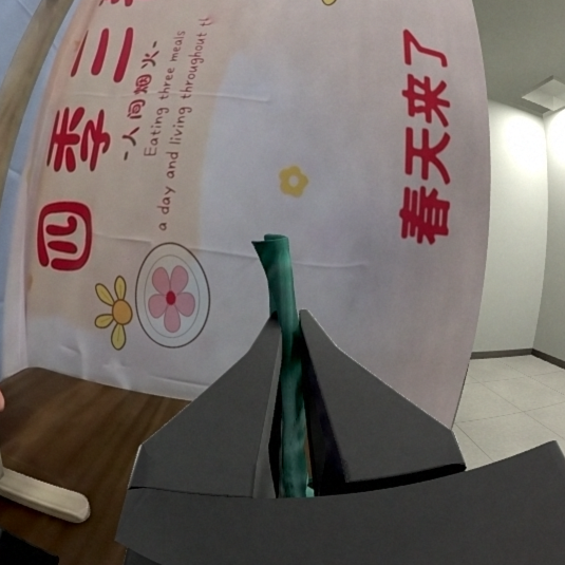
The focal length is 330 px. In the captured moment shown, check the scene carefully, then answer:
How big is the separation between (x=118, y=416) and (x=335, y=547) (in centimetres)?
46.1

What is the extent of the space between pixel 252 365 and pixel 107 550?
0.885 ft

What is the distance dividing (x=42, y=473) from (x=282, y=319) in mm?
347

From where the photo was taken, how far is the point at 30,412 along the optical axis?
13.42 inches

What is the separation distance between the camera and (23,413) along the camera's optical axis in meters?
0.333

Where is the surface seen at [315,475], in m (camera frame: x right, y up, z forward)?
(0.009, -0.057, 0.087)

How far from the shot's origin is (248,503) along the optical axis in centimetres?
3.9

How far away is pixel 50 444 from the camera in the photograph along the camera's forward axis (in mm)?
298

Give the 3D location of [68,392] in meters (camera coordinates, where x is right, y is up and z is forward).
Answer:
(-0.325, -0.179, 0.425)

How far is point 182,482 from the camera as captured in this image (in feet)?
0.133

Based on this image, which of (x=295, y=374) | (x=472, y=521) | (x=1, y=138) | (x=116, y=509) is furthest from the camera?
(x=116, y=509)

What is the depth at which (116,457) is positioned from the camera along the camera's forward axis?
1.036ft

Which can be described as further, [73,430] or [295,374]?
[73,430]

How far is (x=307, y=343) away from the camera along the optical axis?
0.086 m

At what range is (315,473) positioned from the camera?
0.087 m

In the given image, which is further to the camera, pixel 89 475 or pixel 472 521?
pixel 89 475

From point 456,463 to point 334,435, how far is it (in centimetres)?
2.0
